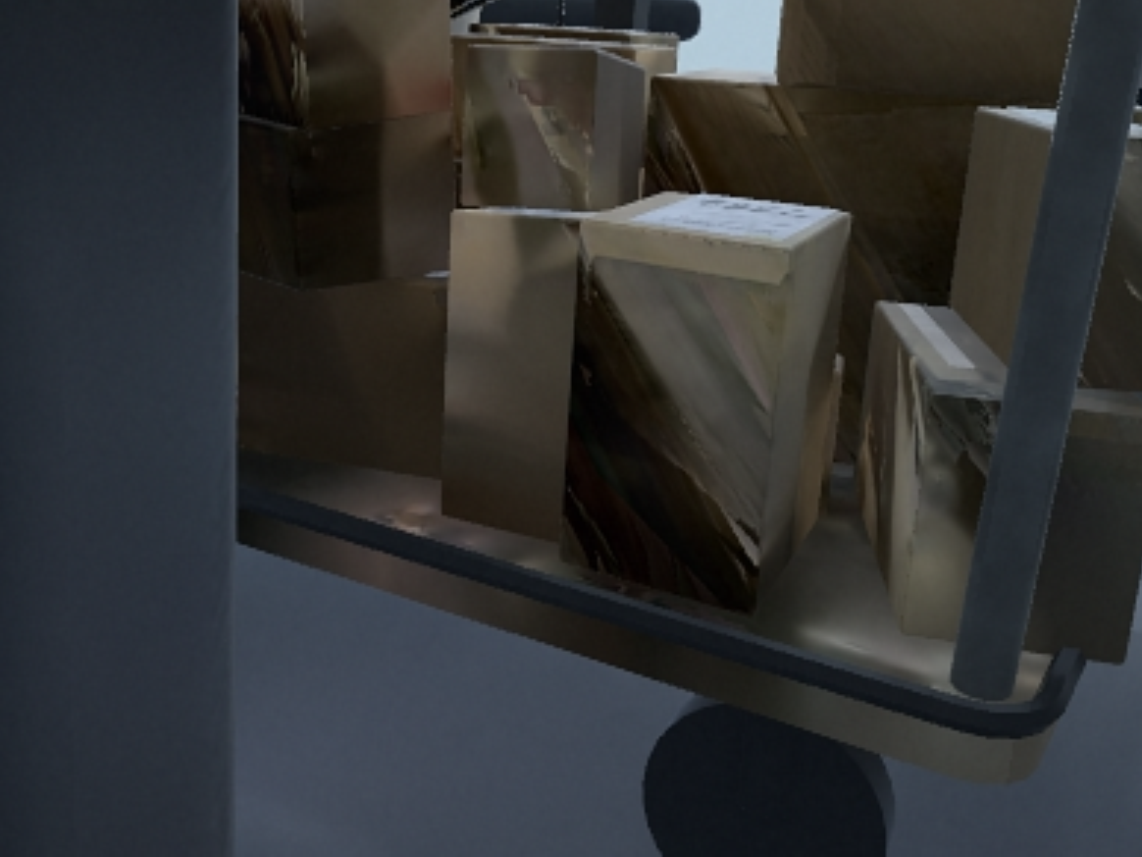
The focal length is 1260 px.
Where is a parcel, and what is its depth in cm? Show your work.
Location: (687, 393)
Edges: (673, 594), (719, 194)
Size in pixels = sqrt((719 - 673)^2 + (594 - 194)^2) = 403 px
Real size: about 20.8 cm
Distance from the camera = focal length * real size / size in pixels = 1260 * 20.8 / 403 = 65.0 cm
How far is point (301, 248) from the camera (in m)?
0.683
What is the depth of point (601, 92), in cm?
69.8
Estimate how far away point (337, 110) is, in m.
0.668
